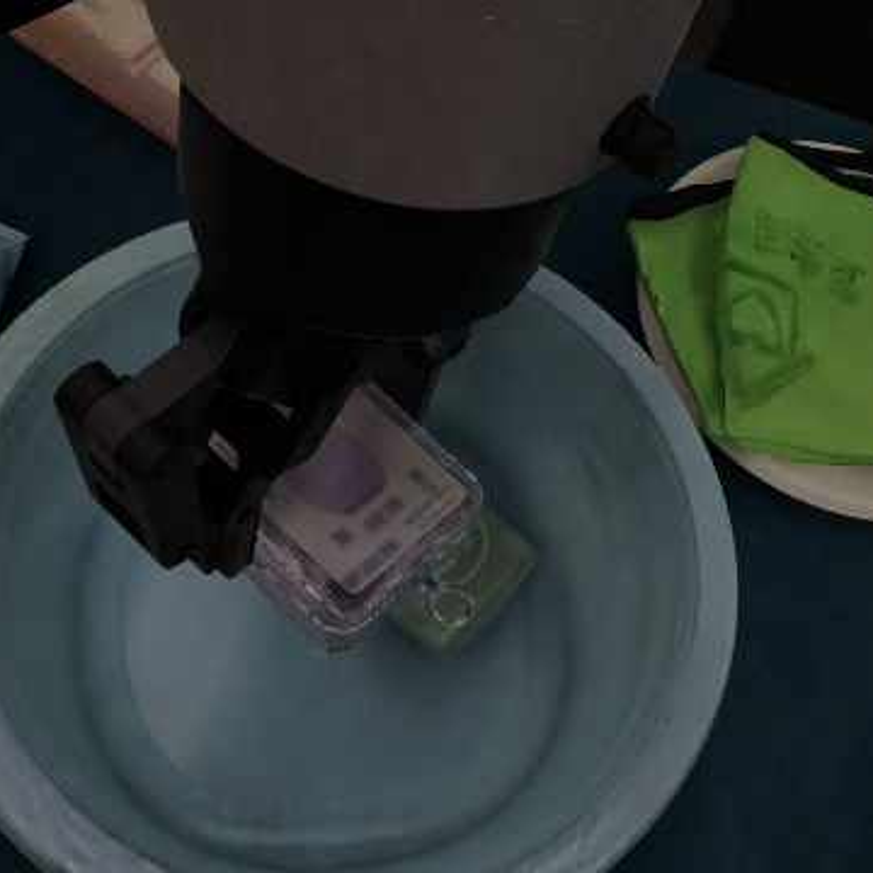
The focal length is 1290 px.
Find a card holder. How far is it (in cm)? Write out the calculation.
Position in the image: (377, 551)
Opposite edges: (299, 625), (453, 458)
Size in the image = √((453 - 299)² + (625 - 458)²) = 227 px
Physical size ≈ 6.1 cm
Distance from the camera = focal length × physical size / size in the image = 1290 × 6.1 / 227 = 34.7 cm
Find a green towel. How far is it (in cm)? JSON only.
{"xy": [799, 311], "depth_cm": 57.7}
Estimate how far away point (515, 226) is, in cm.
22.4
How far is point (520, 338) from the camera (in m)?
0.486
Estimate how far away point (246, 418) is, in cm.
28.8
